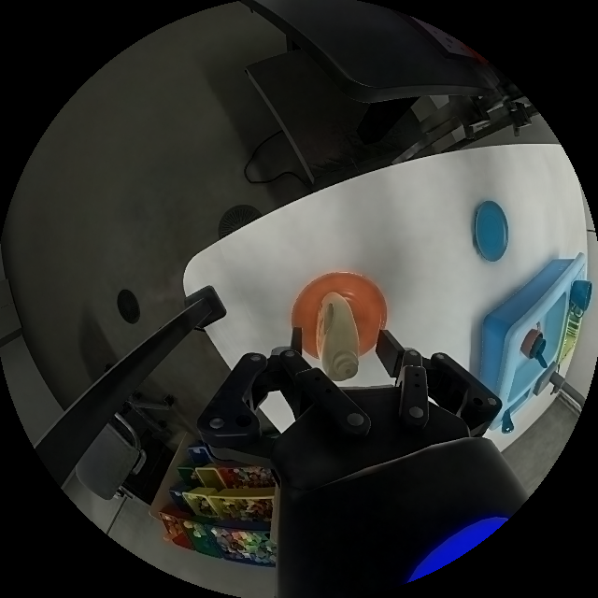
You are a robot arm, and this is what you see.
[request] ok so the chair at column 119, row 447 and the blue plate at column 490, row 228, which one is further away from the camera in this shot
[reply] the chair
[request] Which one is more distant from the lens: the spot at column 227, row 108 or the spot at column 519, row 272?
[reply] the spot at column 227, row 108
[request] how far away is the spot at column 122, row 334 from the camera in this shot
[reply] 1028 mm
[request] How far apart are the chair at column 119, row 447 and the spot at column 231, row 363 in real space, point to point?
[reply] 1302 mm
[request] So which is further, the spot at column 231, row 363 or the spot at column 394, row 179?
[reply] the spot at column 231, row 363
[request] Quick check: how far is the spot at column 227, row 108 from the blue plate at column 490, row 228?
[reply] 1141 mm
